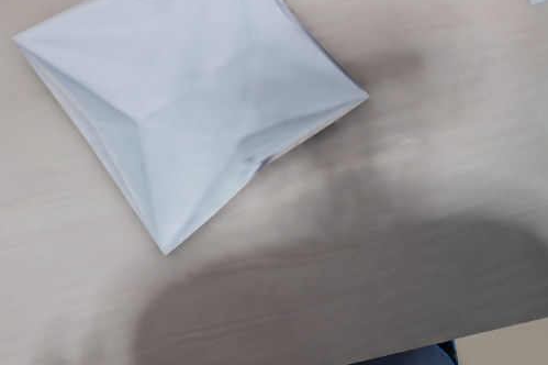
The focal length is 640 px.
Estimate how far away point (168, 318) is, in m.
0.511
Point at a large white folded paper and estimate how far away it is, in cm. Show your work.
Position in the image: (161, 41)
Edges: (100, 137), (275, 1)
Size in the image = sqrt((275 - 100)^2 + (137 - 1)^2) = 222 px
True size ≈ 17.8 cm
Depth = focal length * true size / size in the image = 640 * 17.8 / 222 = 51.3 cm
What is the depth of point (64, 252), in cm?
51.4
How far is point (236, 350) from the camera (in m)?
0.510
